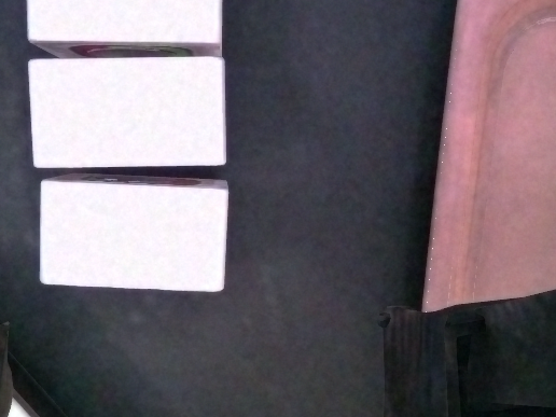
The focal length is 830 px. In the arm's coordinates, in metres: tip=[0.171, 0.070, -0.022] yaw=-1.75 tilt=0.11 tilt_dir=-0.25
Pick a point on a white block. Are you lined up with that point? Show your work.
White block: pixel (101, 99)
Spot straight below the gripper: (207, 280)
Gap right in the image ≈ -0.020 m
Gap up in the image ≈ 0.034 m
Image right, in the arm's axes = (cos(yaw), sin(yaw)) = (cos(-1.75), sin(-1.75)) = (-0.178, -0.984)
Image up, in the arm's axes = (-sin(yaw), cos(yaw)) = (0.984, -0.178)
Move = gap right × image right + gap up × image up = -0.020 × (-0.178, -0.984) + 0.034 × (0.984, -0.178) = (0.037, 0.014) m
Goal = tip + move = (0.171, 0.070) + (0.037, 0.014) = (0.208, 0.084) m
Length of the move = √(0.037² + 0.014²) = 0.040 m
Lined up (within 0.02 m)? 0.040 ≥ 0.02, so no
